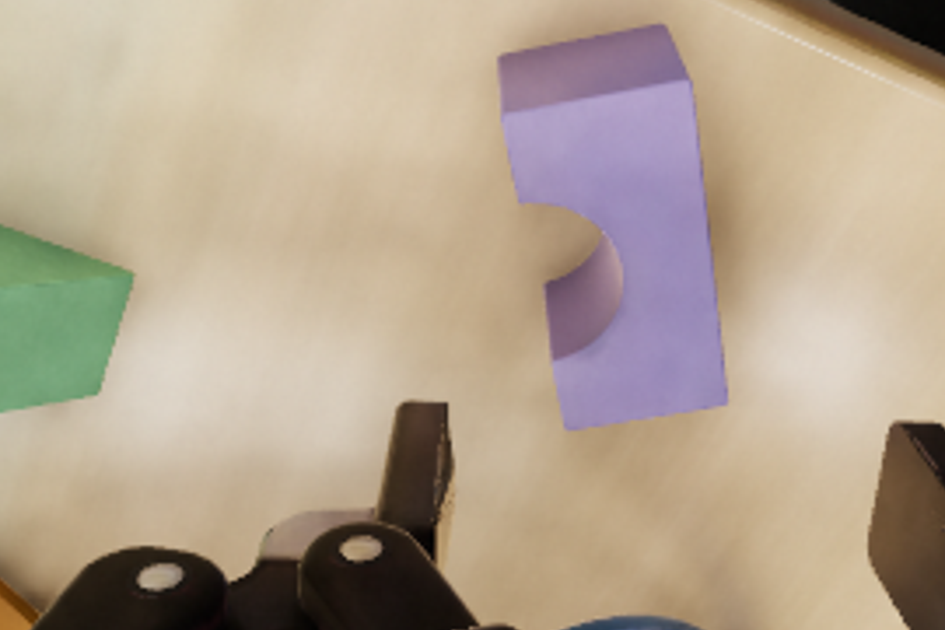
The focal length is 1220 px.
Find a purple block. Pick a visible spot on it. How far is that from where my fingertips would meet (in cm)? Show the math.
Where the fingertips would meet: pixel (655, 457), depth: about 17.0 cm
Purple block: pixel (635, 141), depth: about 23.4 cm
Forward = object depth - fingertip depth = 23.4 - 17.0 = 6.4 cm
Right of the fingertips: about 0.4 cm
Down from the fingertips: about -5.7 cm
Straight-line distance = sqrt(forward^2 + right^2 + down^2) = sqrt(6.4^2 + 0.4^2 + (-5.7)^2) = 8.6 cm
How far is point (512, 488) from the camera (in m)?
0.327
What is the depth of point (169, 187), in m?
0.279
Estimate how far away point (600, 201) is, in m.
0.241
